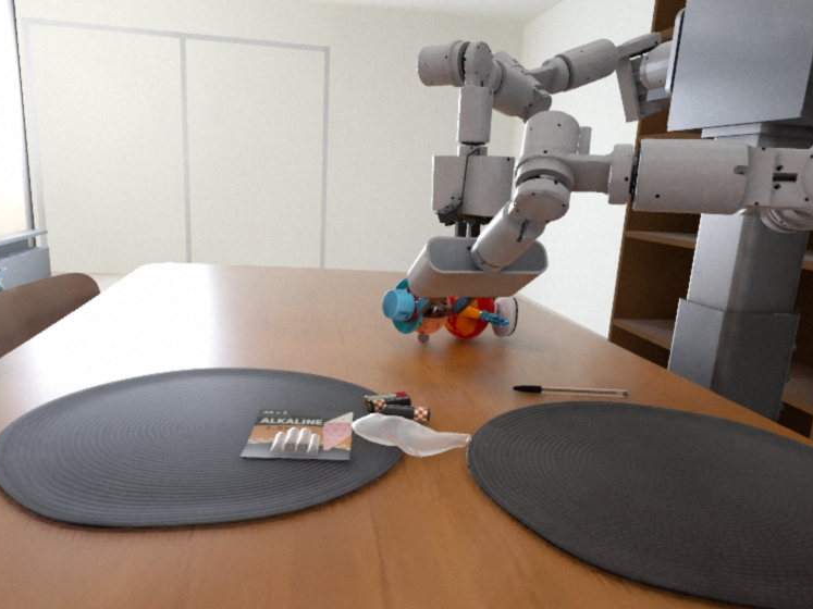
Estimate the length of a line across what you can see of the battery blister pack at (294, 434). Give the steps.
True size: about 9.7 cm
Endpoints: (251, 433), (351, 436)
Size in the image = sqrt((351 - 251)^2 + (436 - 433)^2) = 100 px
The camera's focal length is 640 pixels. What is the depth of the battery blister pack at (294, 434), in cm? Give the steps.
Depth = focal length * true size / size in the image = 640 * 9.7 / 100 = 62.1 cm
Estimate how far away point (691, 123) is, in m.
1.07
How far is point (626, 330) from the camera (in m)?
2.83
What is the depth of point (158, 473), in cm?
53.6
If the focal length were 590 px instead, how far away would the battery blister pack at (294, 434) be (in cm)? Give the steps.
Depth = focal length * true size / size in the image = 590 * 9.7 / 100 = 57.2 cm
